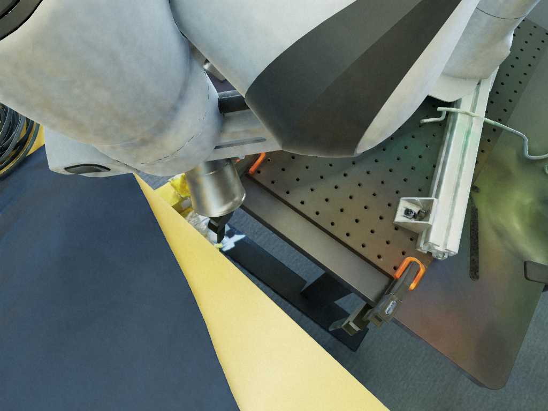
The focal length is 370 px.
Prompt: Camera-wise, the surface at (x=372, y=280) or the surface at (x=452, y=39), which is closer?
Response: The surface at (x=452, y=39)

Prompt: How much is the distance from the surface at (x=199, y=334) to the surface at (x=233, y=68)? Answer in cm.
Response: About 35.8 centimeters

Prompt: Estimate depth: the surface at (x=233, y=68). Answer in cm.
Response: About 16.6 centimeters

